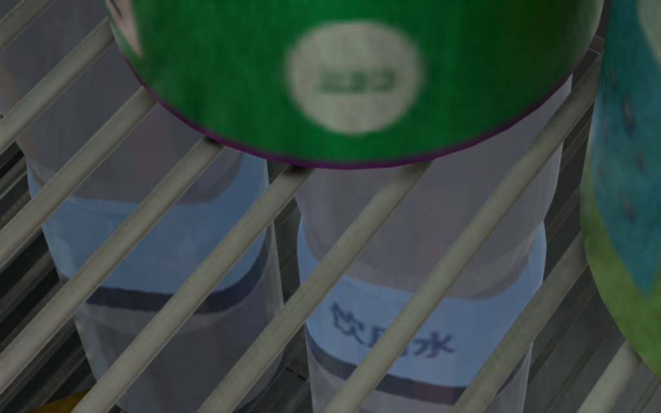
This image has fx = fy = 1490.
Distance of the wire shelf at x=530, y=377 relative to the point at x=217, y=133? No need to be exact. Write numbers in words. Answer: twenty-eight centimetres
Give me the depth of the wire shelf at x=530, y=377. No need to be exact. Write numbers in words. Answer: forty-two centimetres
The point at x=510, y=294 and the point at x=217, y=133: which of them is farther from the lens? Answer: the point at x=510, y=294
